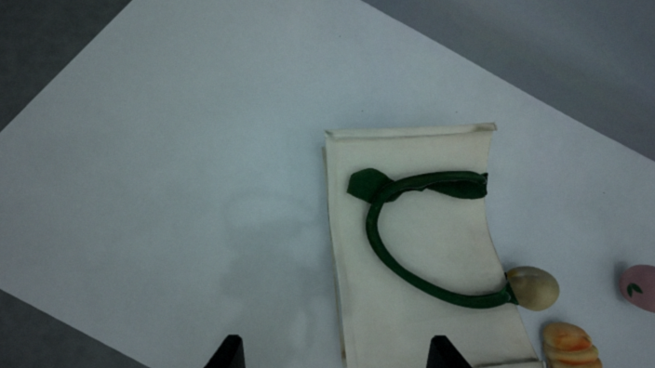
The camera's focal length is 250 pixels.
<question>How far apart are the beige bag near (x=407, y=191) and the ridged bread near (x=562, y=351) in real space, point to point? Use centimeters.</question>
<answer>Approximately 30.8 cm</answer>
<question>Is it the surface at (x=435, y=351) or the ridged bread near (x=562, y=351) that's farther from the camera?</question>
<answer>The ridged bread near (x=562, y=351)</answer>
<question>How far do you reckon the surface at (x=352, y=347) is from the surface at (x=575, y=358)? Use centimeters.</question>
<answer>Approximately 31.3 cm</answer>
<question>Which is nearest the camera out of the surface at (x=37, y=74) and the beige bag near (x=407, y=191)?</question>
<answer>The beige bag near (x=407, y=191)</answer>
